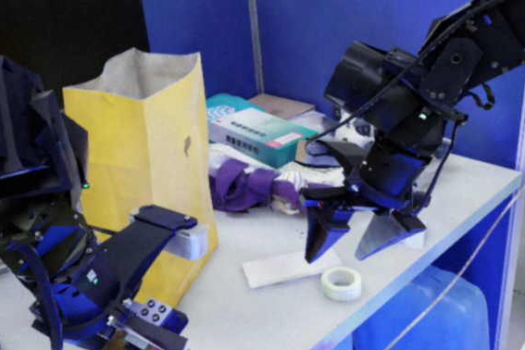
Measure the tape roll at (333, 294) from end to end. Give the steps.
Physical size ≈ 4.5 cm
Endpoints: (321, 284), (360, 284)
Size in pixels = 360 − 321 = 39 px
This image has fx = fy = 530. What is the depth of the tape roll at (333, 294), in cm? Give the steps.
Depth = focal length × physical size / size in pixels = 530 × 4.5 / 39 = 61.2 cm
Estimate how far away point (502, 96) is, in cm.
83.0
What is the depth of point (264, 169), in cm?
81.0
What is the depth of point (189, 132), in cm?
56.8
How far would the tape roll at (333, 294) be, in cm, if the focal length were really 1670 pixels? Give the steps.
Depth = focal length × physical size / size in pixels = 1670 × 4.5 / 39 = 192.7 cm
